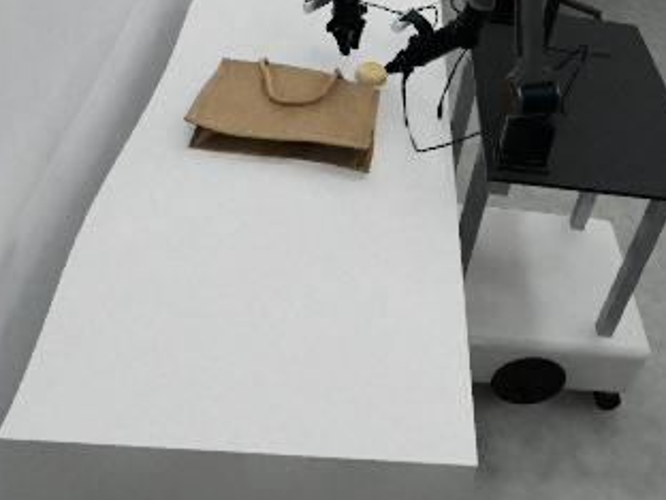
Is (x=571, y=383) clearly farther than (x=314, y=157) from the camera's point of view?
Yes

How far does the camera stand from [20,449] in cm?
116.0

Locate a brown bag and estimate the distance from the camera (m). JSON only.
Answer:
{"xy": [278, 120], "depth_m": 1.614}

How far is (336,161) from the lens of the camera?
62.52 inches

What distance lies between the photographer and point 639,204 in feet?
9.141

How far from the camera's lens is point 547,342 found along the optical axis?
1.972 m

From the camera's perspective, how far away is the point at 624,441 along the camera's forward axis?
6.808ft

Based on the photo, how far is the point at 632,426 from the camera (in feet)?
6.919

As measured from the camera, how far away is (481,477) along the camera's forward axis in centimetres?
198.0

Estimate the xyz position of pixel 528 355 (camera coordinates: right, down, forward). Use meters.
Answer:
(0.495, 0.267, 1.992)

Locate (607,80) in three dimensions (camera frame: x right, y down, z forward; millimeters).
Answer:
(644, -397, 1758)

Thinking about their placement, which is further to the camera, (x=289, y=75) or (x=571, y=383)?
(x=571, y=383)

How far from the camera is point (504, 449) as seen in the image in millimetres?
2037

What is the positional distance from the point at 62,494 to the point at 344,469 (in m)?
0.394

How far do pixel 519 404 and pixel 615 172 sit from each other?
84.9 centimetres

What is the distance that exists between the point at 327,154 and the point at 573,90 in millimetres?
588

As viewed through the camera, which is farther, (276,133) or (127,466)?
(276,133)

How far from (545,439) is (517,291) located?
0.383 m
